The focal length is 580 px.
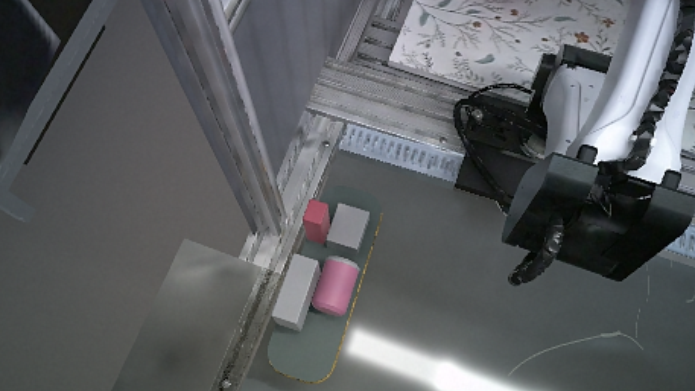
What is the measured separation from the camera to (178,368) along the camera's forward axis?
26.41 inches

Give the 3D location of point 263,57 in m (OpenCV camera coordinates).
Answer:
(-0.084, -0.137, 0.572)

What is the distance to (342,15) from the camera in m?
0.846

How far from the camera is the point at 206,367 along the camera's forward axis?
67.2 centimetres

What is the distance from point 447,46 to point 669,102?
482mm

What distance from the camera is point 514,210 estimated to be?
0.468 m

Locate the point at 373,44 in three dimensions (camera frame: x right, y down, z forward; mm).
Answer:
(37, -223, 865)

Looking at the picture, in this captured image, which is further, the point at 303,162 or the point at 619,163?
the point at 303,162

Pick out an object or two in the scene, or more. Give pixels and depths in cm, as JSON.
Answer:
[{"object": "light grey block", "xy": [301, 282], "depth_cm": 59.4}, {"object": "red block", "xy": [317, 233], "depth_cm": 63.0}]

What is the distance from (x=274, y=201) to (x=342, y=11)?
32.4 cm

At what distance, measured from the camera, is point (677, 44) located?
374 millimetres

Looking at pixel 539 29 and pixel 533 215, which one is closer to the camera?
pixel 533 215

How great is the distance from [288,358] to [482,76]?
18.39 inches

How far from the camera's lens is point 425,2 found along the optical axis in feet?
2.835

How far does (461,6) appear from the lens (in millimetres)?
861

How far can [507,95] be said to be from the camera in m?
0.806

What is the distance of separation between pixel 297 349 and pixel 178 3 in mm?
403

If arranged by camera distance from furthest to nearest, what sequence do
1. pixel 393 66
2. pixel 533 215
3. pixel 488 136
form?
pixel 393 66 > pixel 488 136 > pixel 533 215
